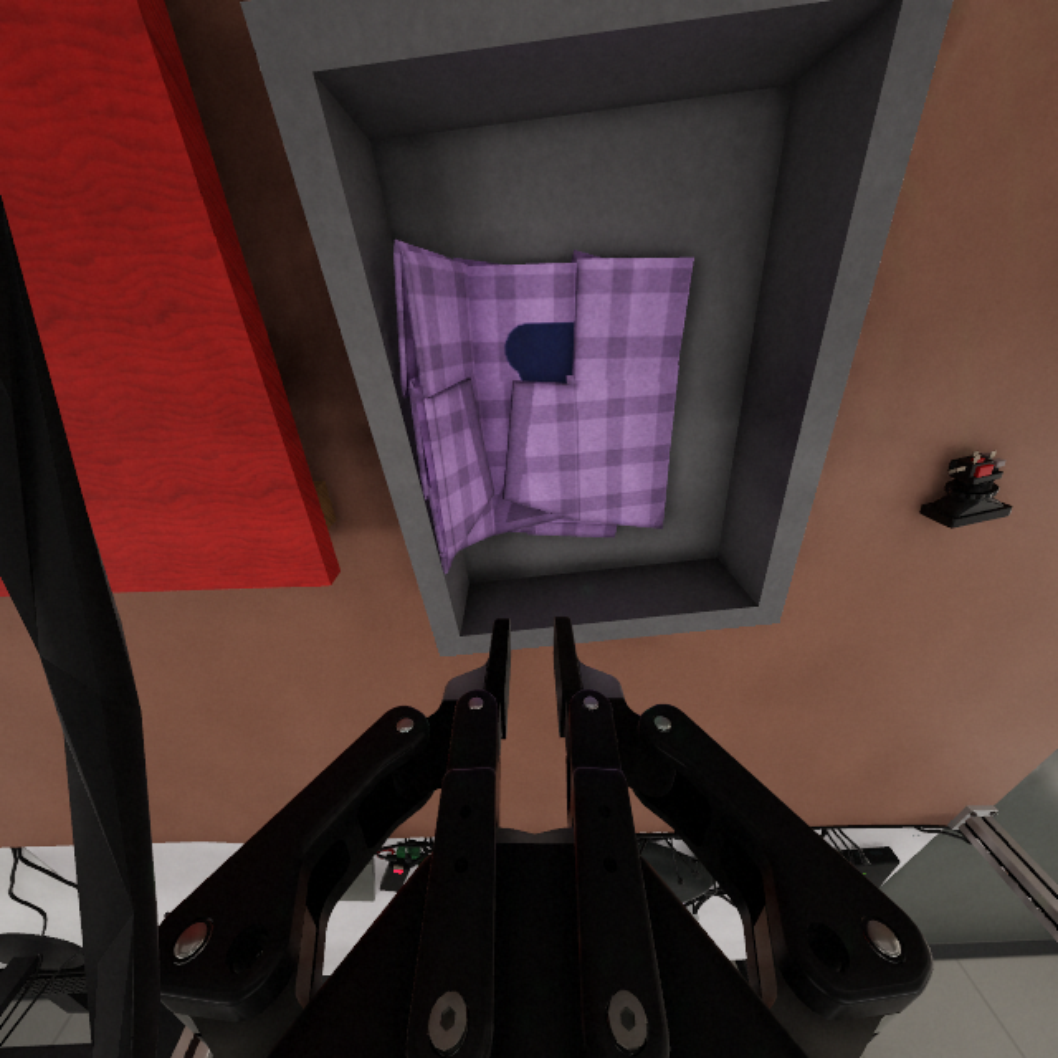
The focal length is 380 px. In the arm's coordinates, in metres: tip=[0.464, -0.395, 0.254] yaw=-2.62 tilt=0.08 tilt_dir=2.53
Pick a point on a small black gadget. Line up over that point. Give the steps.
Small black gadget: pixel (972, 505)
Where the gripper would land: (523, 470)
Error right in the image ≈ 0.399 m
Error up in the image ≈ -0.033 m
Image right, in the arm's axes = (cos(yaw), sin(yaw)) = (cos(-2.62), sin(-2.62)) = (-0.867, -0.498)
Image up, in the arm's axes = (-sin(yaw), cos(yaw)) = (0.498, -0.867)
Move = error right × image right + error up × image up = 0.399 × (-0.867, -0.498) + (-0.033) × (0.498, -0.867) = (-0.362, -0.170) m
Goal = tip + move = (0.464, -0.395) + (-0.362, -0.170) = (0.102, -0.565) m
Length of the move = √((-0.362)² + (-0.170)²) = 0.400 m
Lined up before the move (within 0.02 m)? 0.400 ≥ 0.02, so no
